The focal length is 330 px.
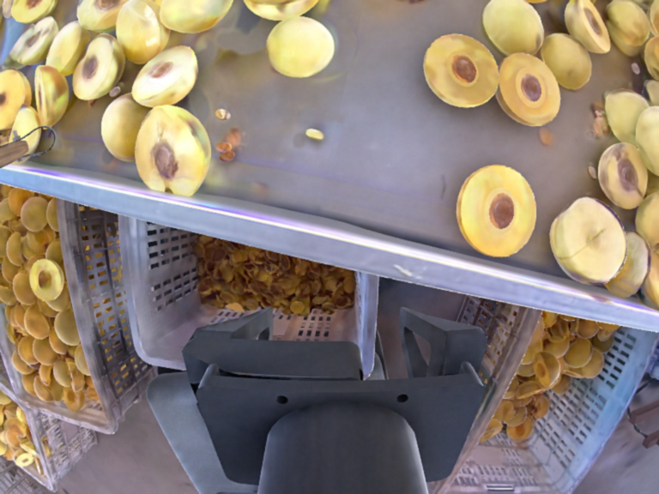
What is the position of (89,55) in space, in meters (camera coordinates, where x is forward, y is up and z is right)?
(0.228, 0.190, -0.238)

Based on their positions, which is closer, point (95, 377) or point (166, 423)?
point (95, 377)

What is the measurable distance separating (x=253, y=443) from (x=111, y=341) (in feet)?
1.88

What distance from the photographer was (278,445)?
92 mm

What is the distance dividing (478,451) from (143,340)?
28.45 inches

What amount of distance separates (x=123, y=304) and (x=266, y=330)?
54.8cm

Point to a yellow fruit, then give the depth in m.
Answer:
(498, 173), 0.226 m

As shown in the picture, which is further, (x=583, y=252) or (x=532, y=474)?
(x=532, y=474)

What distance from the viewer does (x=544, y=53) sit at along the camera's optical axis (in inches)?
9.17

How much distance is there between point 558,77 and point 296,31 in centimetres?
24.5

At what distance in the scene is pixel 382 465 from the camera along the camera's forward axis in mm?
78

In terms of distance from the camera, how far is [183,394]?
20.69 inches

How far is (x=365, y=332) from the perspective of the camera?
40.4 cm

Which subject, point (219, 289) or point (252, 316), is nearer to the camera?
point (252, 316)

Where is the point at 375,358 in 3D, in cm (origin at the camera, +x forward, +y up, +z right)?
(52.3, -18.5, 7.6)

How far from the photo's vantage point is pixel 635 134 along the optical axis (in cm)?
21.6

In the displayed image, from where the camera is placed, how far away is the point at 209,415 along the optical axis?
105mm

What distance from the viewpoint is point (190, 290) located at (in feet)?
1.98
